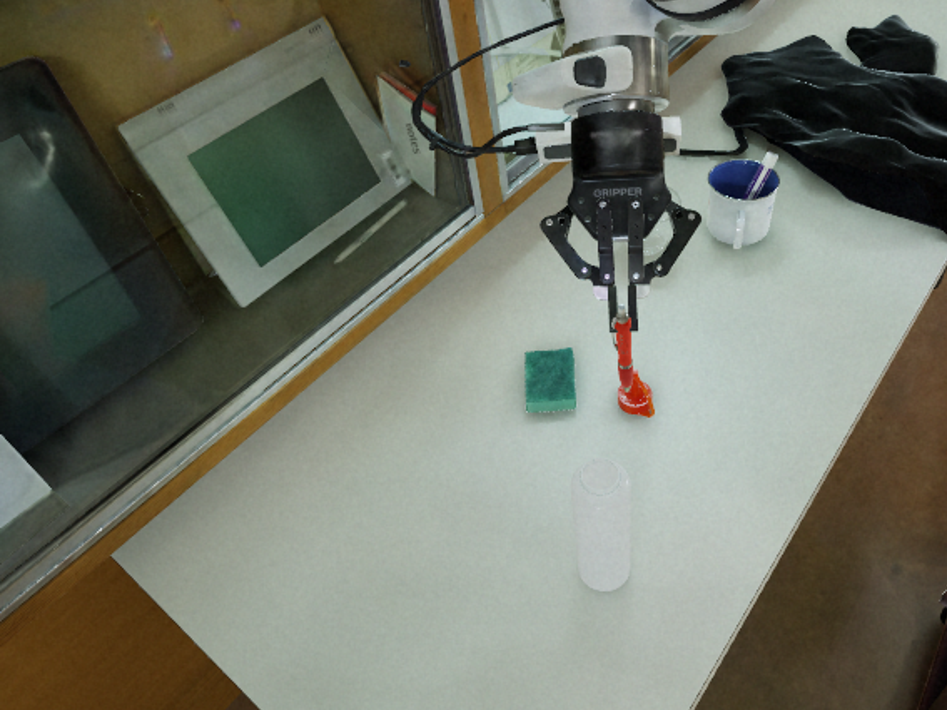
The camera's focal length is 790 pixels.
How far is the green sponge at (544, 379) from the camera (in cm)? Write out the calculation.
Actual span ≈ 6.0 cm
Edges: (524, 381), (574, 378)
Span in the image = √((574 − 524)² + (381 − 378)²) = 50 px
Depth = focal length × actual span ÷ span in the image = 790 × 6.0 ÷ 50 = 94.8 cm
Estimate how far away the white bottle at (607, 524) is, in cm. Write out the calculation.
Actual span ≈ 4.9 cm
Edges: (574, 524), (629, 524)
Span in the image = 629 − 574 = 55 px
Depth = focal length × actual span ÷ span in the image = 790 × 4.9 ÷ 55 = 70.4 cm
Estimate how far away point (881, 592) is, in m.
1.506
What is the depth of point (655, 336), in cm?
101.0
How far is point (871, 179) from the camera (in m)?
1.170
